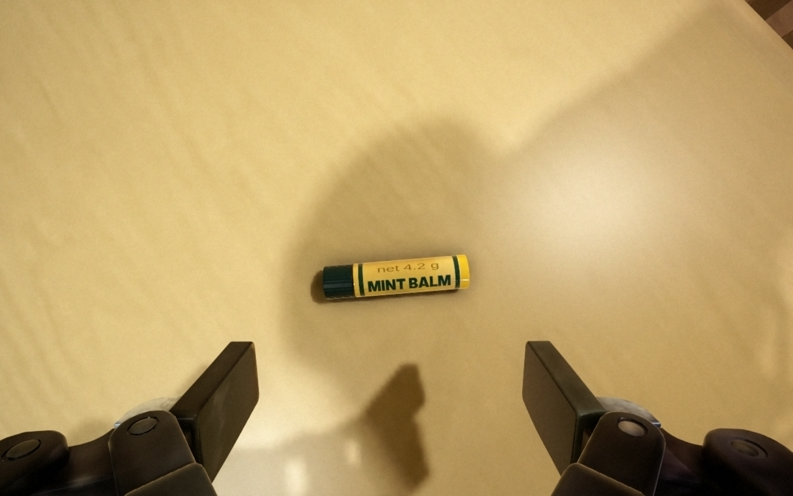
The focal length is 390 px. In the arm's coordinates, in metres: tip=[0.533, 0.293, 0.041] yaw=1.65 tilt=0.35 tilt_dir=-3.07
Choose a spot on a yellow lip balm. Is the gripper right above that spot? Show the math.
Yellow lip balm: pixel (373, 276)
Spot straight below the gripper: (392, 333)
Error right in the picture: about -0.009 m
Error up in the picture: about 0.027 m
Picture right, in the arm's axes = (cos(yaw), sin(yaw)) = (cos(1.65), sin(1.65)) = (-0.079, 0.997)
Picture up, in the arm's axes = (-sin(yaw), cos(yaw)) = (-0.997, -0.079)
Move = error right * picture right + error up * picture up = -0.009 * (-0.079, 0.997) + 0.027 * (-0.997, -0.079) = (-0.026, -0.011) m
Goal = tip + move = (0.533, 0.293) + (-0.026, -0.011) = (0.507, 0.282) m
Length of the move = sqrt((-0.026)^2 + (-0.011)^2) = 0.028 m
Lined up (within 0.02 m)? 0.028 >= 0.02, so no
